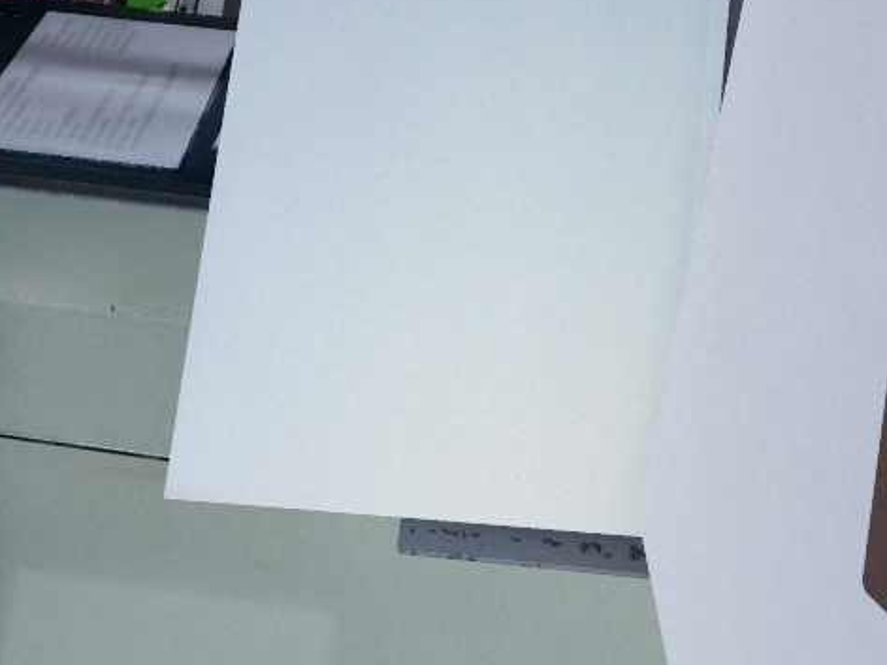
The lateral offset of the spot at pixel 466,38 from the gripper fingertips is 6.9 centimeters to the right.
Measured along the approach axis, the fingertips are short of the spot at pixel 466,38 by 38.8 centimeters.
